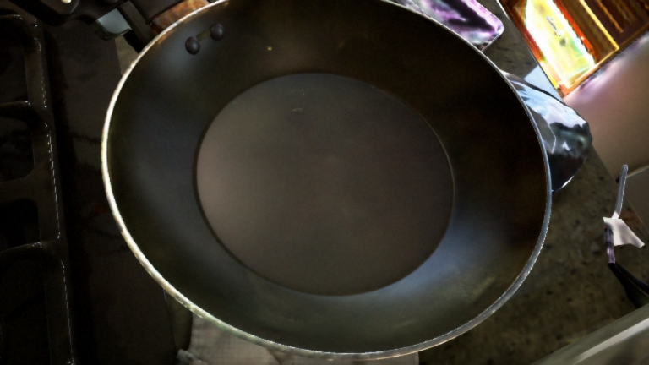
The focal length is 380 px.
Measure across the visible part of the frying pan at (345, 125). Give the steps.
True span ≈ 19.6 cm
Edges: (103, 180), (550, 180)
Span in the image = 550 − 103 = 447 px
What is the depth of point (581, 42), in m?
1.590
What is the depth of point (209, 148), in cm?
20.2
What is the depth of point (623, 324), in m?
0.249
